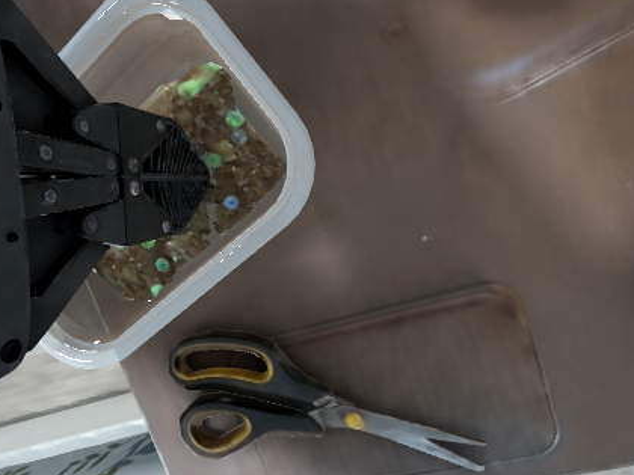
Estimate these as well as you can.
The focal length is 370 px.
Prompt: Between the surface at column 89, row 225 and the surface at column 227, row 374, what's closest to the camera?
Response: The closer one is the surface at column 89, row 225.

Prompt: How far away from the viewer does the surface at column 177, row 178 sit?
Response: 15.8cm, roughly.

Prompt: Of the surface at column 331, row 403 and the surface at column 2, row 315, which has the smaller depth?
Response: The surface at column 2, row 315 sits closer.

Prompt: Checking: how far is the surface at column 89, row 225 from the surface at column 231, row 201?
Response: About 8.7cm.

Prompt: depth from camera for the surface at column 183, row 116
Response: Looks like 18.9cm.

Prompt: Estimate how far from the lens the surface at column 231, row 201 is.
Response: Roughly 19.1cm from the viewpoint.

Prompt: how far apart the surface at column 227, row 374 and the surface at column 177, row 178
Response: They're about 11.4cm apart.

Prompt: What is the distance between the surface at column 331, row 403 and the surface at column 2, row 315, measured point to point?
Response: Just about 17.1cm.

